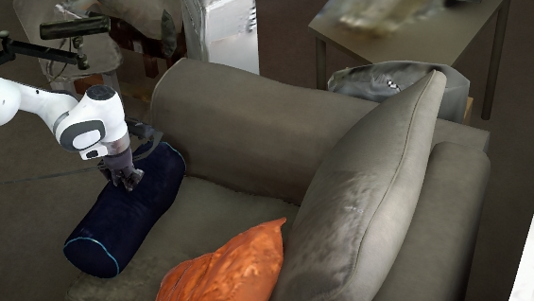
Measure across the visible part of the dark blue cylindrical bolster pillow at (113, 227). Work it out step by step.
True size: about 42.7 cm
Edge pixels: (82, 271), (173, 148)
Apparent size = sqrt((173 - 82)^2 + (271 - 148)^2) = 153 px
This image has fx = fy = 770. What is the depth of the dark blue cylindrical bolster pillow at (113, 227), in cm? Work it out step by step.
Depth = focal length * true size / apparent size = 770 * 42.7 / 153 = 214.9 cm
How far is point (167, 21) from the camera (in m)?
2.597
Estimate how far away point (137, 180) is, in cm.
202.1
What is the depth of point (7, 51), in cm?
209.0
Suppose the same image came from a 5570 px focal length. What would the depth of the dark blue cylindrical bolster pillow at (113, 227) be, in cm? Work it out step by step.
Depth = focal length * true size / apparent size = 5570 * 42.7 / 153 = 1554.5 cm
